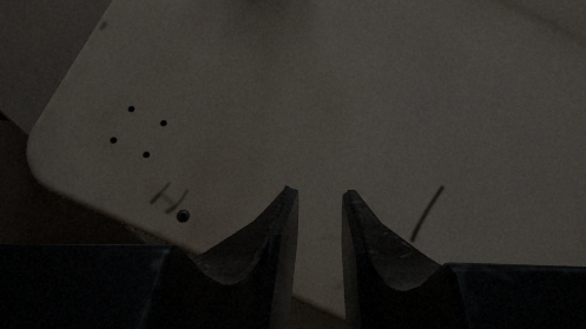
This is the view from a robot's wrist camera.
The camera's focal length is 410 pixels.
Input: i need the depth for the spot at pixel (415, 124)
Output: 277 millimeters
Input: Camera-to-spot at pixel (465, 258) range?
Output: 260 millimeters
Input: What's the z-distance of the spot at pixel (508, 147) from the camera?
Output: 274 millimeters
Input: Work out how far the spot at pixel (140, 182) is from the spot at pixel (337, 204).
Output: 126 millimeters
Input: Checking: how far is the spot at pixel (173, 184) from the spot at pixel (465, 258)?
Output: 193 millimeters
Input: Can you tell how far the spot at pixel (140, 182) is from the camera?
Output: 269 millimeters
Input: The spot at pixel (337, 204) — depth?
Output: 266 millimeters
